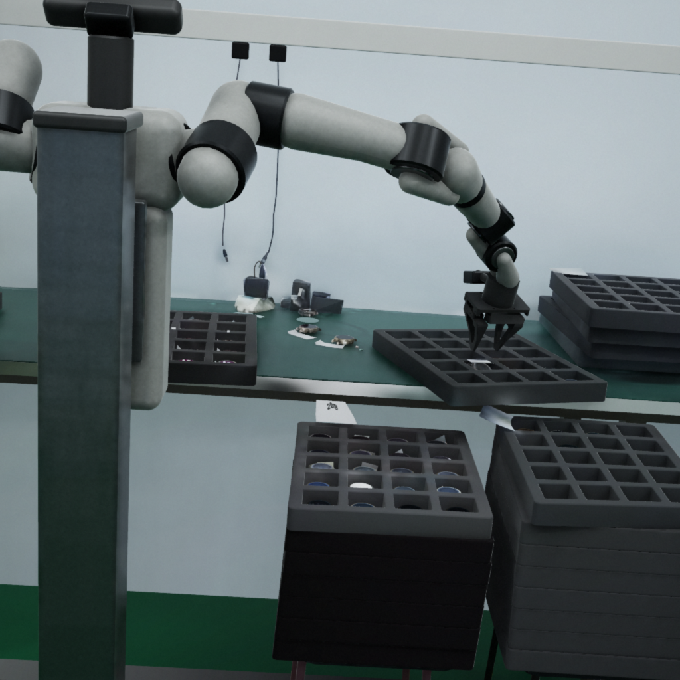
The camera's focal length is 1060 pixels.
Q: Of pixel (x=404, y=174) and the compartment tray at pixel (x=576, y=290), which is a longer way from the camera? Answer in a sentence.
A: The compartment tray at pixel (x=576, y=290) is the more distant one.
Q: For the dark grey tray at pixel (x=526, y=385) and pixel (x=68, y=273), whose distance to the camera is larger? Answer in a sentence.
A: That's the dark grey tray at pixel (x=526, y=385).
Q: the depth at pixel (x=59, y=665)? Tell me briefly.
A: About 1.42 metres.
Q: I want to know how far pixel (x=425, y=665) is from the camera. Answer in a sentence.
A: It's roughly 1.59 metres from the lens.
